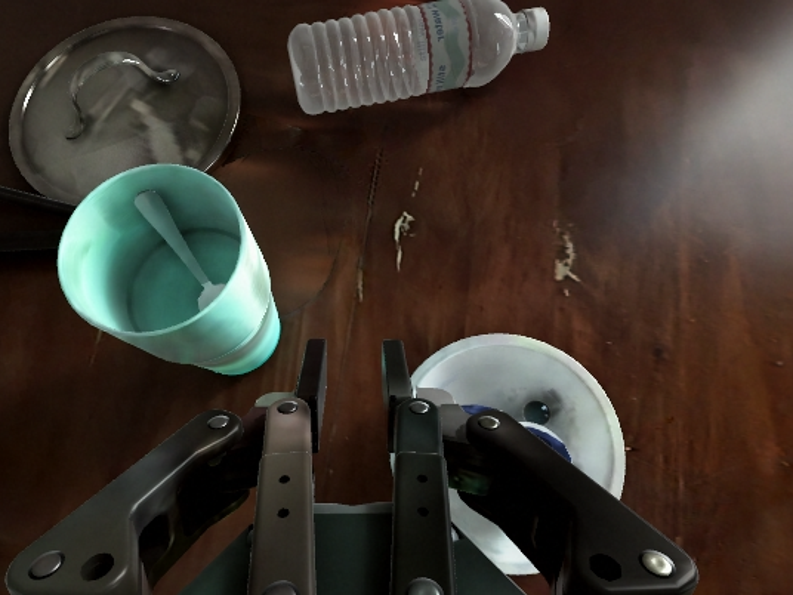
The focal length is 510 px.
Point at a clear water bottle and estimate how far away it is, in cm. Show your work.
Location: (480, 36)
Endpoints: (292, 71), (528, 30)
Size in pixels = √((528 - 292)² + (71 - 30)²) = 240 px
Real size ≈ 18.1 cm
Depth = focal length · real size / size in pixels = 510 · 18.1 / 240 = 38.5 cm
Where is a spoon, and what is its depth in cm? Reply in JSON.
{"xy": [147, 202], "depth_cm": 25.7}
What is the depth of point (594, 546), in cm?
10.0
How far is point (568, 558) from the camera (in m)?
0.10
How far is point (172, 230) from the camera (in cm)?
27.6
